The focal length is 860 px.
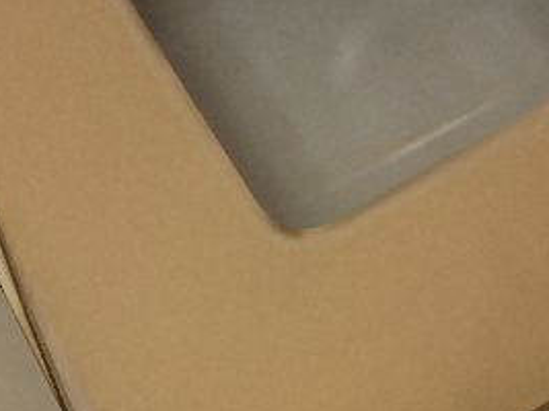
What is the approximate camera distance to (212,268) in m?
0.098

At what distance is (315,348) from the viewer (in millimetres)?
95

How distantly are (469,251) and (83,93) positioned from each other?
50mm

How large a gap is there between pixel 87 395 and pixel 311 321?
0.026 meters

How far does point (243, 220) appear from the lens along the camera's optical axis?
0.100 m

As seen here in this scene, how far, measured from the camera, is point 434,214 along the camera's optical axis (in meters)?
0.100

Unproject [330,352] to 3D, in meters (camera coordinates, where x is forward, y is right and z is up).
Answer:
(0.095, 0.006, -0.016)

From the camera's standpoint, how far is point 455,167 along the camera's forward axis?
101 millimetres

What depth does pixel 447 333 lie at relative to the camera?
3.76 inches

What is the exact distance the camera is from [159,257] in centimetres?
9.9

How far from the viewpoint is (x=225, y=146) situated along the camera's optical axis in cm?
17.3

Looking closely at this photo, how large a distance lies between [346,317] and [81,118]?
0.040 m

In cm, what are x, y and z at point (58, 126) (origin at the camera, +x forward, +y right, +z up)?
(10.5, -2.6, 1.0)

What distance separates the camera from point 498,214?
0.100 m

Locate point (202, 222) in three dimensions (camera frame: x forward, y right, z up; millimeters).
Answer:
(100, -8, -2)
